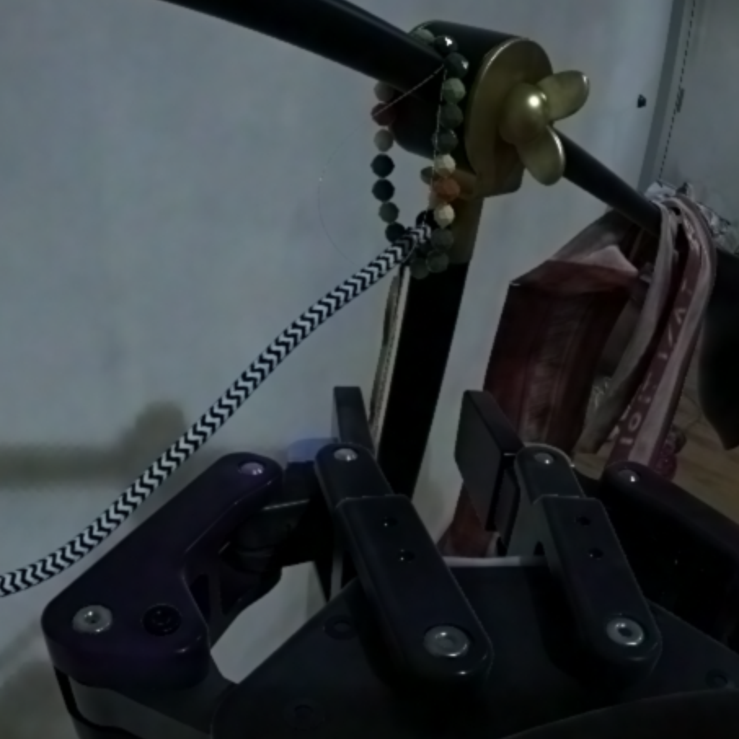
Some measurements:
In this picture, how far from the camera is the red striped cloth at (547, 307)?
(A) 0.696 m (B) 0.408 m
(B)
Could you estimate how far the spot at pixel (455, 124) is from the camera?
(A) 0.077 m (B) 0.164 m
(B)
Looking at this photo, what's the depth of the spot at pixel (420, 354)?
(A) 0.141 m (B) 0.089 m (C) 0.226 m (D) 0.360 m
(C)
